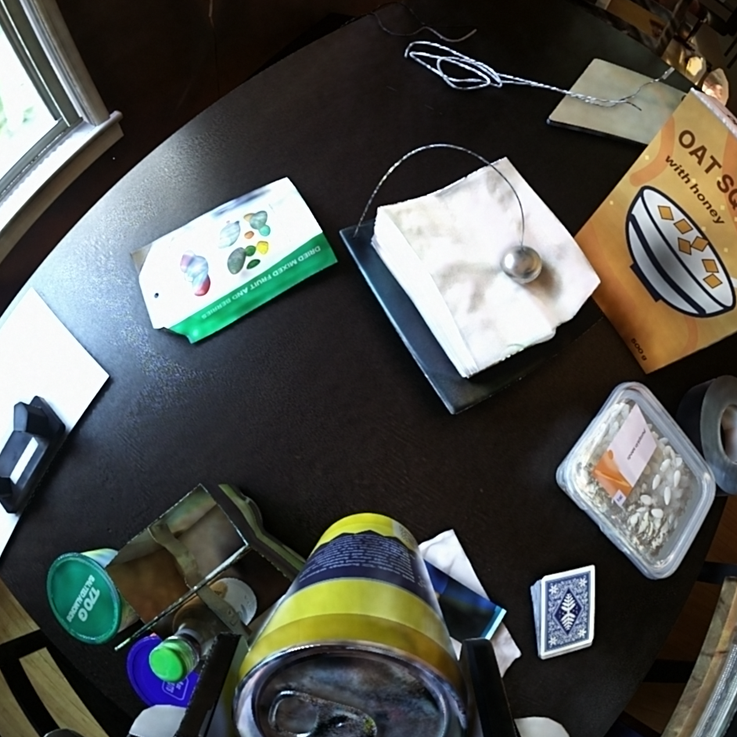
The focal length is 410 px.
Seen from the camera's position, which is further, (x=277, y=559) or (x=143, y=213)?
(x=143, y=213)

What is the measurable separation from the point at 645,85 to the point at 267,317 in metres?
0.959

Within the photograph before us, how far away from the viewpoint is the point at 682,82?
69.1 cm

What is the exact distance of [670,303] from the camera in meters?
0.343

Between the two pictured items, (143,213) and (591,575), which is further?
(143,213)

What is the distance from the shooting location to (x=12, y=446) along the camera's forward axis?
0.337 m

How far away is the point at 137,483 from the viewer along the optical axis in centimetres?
35.9

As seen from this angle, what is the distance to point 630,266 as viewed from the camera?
14.54 inches

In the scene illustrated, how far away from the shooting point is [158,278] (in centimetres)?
41.7

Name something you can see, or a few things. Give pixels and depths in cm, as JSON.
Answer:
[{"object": "dark square tray", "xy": [422, 336], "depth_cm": 38.6}, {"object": "black double post stand", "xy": [36, 428], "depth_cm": 32.8}, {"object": "clear snack container", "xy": [665, 496], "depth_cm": 32.0}, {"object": "silver topped can", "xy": [391, 677], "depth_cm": 7.1}]

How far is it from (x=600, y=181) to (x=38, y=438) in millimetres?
820

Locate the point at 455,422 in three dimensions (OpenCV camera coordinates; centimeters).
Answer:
(8.6, 5.3, 39.7)

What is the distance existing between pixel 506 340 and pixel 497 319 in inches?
0.79

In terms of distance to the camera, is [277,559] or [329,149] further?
[329,149]

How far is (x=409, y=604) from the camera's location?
0.308ft

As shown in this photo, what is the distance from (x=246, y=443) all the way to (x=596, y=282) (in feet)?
1.240

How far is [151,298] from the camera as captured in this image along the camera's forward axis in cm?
41.2

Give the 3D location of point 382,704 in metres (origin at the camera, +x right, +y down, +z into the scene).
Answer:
(0.002, 0.074, 0.069)
